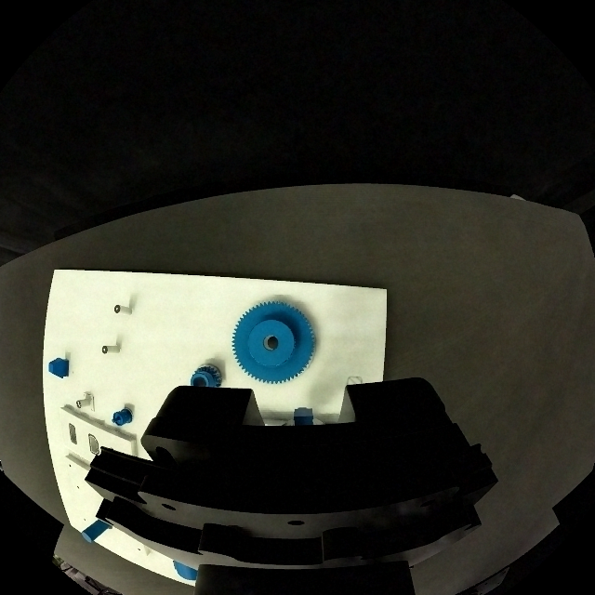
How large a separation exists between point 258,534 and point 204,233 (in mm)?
228

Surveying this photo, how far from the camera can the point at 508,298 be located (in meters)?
0.203

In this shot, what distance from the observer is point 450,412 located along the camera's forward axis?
18.4cm

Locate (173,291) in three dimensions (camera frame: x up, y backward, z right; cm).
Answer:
(0.5, -20.0, -10.9)

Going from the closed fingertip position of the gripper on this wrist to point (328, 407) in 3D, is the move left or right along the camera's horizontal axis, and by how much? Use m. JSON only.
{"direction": "right", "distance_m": 0.021}

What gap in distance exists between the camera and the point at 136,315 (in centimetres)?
19.6

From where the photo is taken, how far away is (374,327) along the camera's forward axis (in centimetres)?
19.3

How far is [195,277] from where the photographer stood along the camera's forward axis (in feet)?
0.662

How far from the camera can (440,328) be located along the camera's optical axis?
0.652 feet

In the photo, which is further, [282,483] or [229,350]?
[229,350]

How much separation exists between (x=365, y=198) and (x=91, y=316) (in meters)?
0.304

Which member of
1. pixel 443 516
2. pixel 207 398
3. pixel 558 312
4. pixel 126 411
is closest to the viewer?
pixel 443 516

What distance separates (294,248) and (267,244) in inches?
0.94

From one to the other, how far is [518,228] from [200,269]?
1.221ft

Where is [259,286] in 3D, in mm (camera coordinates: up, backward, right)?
(9, -200, -30)

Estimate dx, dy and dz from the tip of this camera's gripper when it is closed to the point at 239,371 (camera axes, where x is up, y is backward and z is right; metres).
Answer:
(0.024, -0.041, -0.049)

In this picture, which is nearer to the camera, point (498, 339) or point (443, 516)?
point (443, 516)

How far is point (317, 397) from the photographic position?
0.184m

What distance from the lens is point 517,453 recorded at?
16.9 cm

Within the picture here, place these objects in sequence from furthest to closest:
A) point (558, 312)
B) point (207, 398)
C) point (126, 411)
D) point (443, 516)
1. point (558, 312)
2. point (126, 411)
3. point (207, 398)
4. point (443, 516)

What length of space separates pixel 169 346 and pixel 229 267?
87mm

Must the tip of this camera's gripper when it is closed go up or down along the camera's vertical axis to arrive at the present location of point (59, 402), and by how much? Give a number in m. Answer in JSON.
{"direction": "down", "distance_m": 0.041}

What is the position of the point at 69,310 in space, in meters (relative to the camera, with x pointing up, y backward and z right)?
(-0.015, -0.197, -0.258)

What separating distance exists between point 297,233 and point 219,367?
0.132 m

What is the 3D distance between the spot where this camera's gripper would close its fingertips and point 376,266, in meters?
0.142

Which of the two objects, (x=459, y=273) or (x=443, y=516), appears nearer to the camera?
(x=443, y=516)

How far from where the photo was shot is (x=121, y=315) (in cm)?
19.6
